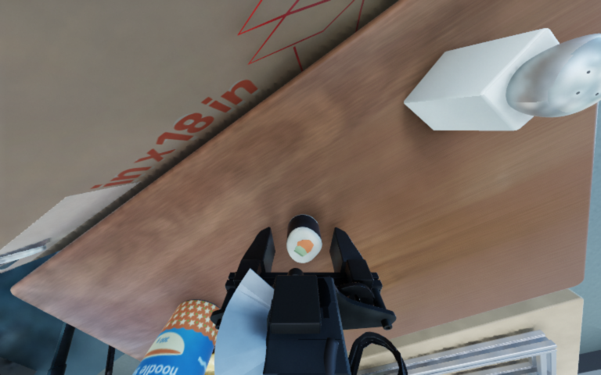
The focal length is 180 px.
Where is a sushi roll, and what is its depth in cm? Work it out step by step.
Position in the image: (304, 232)
Endpoints: (304, 215), (304, 263)
Size in pixels = 263 - 215 = 48 px
True size ~ 4.1 cm
Depth = focal length * true size / size in pixels = 180 * 4.1 / 48 = 15.4 cm
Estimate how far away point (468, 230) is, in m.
0.171
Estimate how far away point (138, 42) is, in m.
0.060
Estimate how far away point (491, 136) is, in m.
0.135
